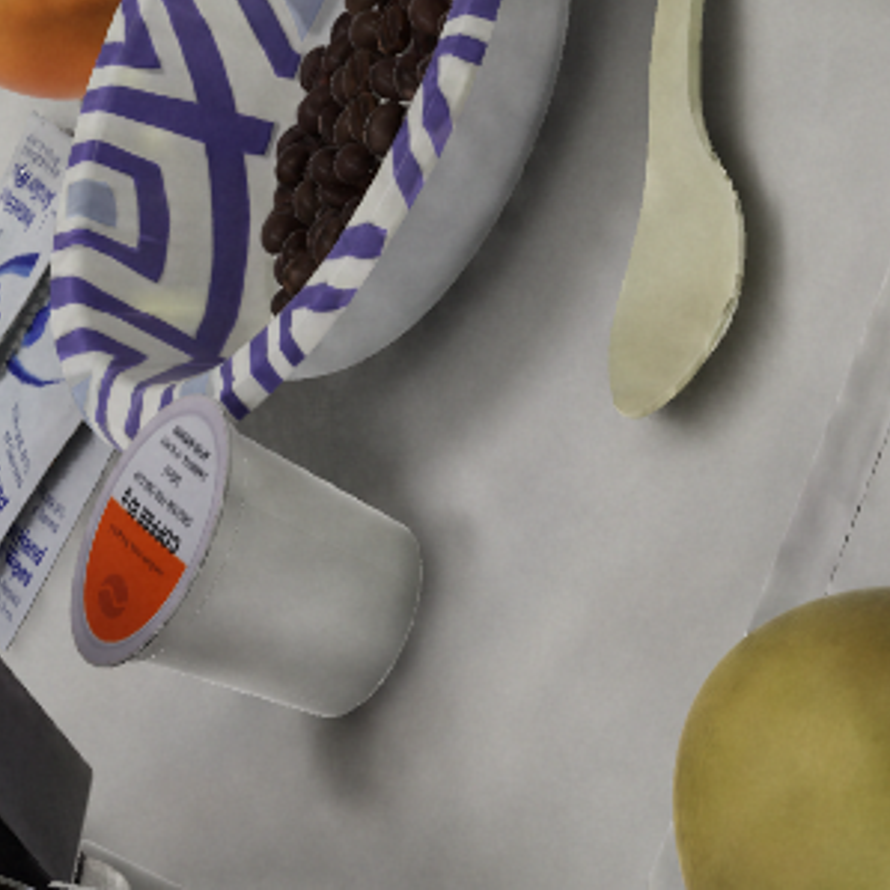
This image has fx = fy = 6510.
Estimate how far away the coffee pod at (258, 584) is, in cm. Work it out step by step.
Actual size ≈ 6.1 cm
Edge pixels: (95, 503), (398, 654)
Apparent size = √((398 - 95)² + (654 - 503)²) = 339 px
Distance = focal length × actual size / apparent size = 6510 × 6.1 / 339 = 117.1 cm
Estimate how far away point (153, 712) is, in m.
1.20
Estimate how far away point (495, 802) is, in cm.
108.0
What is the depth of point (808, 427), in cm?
104.5
